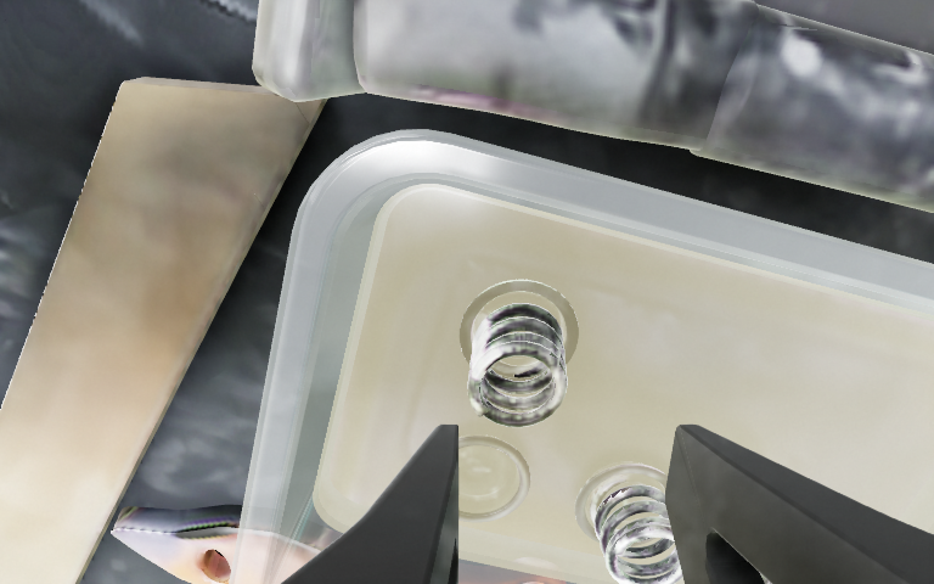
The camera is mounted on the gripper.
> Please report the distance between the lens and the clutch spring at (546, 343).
11.4 centimetres
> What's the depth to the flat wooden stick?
13.0 centimetres
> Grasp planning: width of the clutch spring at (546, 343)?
1.8 centimetres
